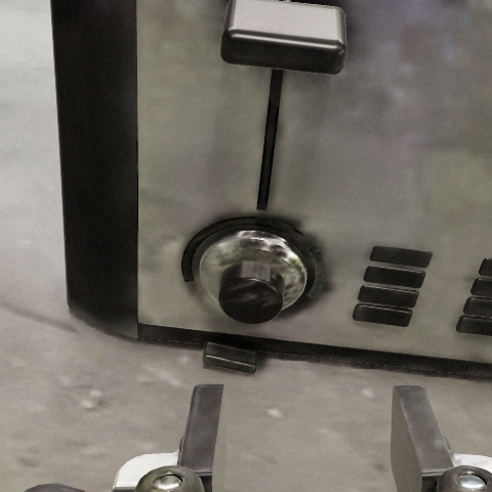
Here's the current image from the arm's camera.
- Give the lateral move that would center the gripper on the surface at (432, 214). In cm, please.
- Right by 4.4 cm.
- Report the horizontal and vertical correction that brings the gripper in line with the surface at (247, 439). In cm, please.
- Left by 1.8 cm, then down by 5.6 cm.
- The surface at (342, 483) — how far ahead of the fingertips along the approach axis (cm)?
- ~7.0 cm.
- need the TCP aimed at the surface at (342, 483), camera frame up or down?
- Down.
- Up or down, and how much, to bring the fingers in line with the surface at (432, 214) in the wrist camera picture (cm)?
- Up by 2.8 cm.
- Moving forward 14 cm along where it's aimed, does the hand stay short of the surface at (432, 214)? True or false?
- False.
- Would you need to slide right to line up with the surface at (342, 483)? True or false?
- True.
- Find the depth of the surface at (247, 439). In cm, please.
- ~27.7 cm.
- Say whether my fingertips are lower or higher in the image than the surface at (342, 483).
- Higher.
